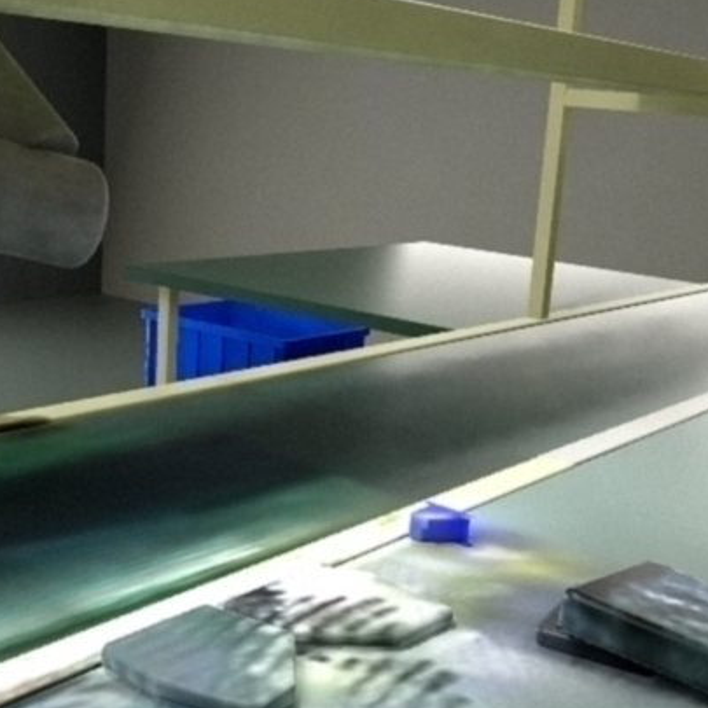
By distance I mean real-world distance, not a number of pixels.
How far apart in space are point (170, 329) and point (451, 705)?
1.902m

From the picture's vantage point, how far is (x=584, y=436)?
149.7 cm

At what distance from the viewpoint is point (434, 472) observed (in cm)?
130.2

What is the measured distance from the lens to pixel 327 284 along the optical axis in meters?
2.547

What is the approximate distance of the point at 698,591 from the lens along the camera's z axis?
883 mm

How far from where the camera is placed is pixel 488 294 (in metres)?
2.572

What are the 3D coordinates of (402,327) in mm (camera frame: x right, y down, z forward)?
(85, -45, 2199)

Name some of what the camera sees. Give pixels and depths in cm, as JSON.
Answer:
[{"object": "dark tapered slab", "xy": [687, 651], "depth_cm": 80.4}, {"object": "flat polygonal slab", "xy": [198, 656], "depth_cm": 79.6}]

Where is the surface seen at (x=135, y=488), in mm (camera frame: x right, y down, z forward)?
(-203, 126, 1184)

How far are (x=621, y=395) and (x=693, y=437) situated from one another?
0.226m

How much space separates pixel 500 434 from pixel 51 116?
668 mm

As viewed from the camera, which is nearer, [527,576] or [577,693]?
[577,693]

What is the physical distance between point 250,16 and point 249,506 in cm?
42.6

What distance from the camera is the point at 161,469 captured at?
49.20 inches

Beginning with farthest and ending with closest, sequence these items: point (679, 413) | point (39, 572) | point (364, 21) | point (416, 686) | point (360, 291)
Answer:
1. point (360, 291)
2. point (679, 413)
3. point (364, 21)
4. point (39, 572)
5. point (416, 686)

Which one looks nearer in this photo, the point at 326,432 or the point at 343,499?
the point at 343,499

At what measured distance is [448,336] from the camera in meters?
2.052

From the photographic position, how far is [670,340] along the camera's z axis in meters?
2.213
